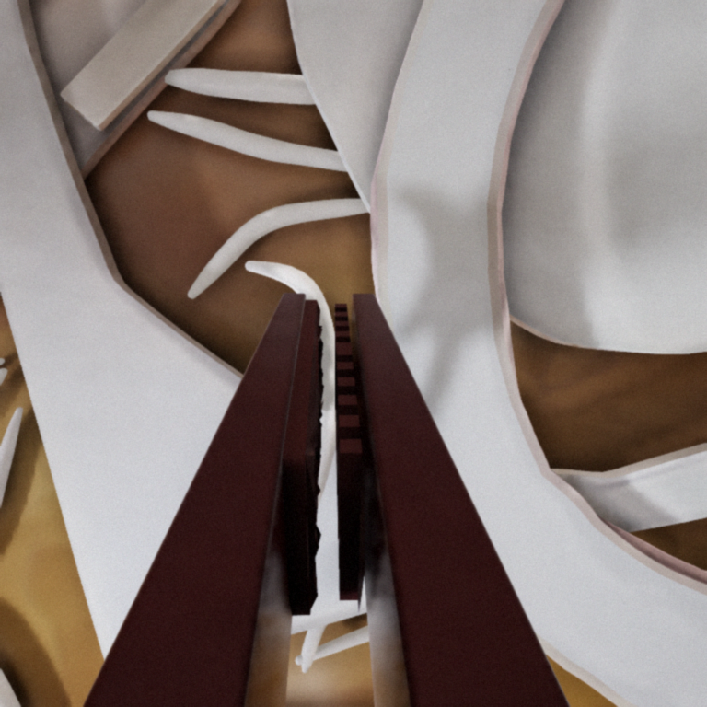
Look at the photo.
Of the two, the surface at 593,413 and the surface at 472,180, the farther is the surface at 593,413.
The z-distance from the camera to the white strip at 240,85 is 11.2 cm.
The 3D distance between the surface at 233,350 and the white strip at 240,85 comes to 6.6 cm.
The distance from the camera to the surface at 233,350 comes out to 11.4 cm.
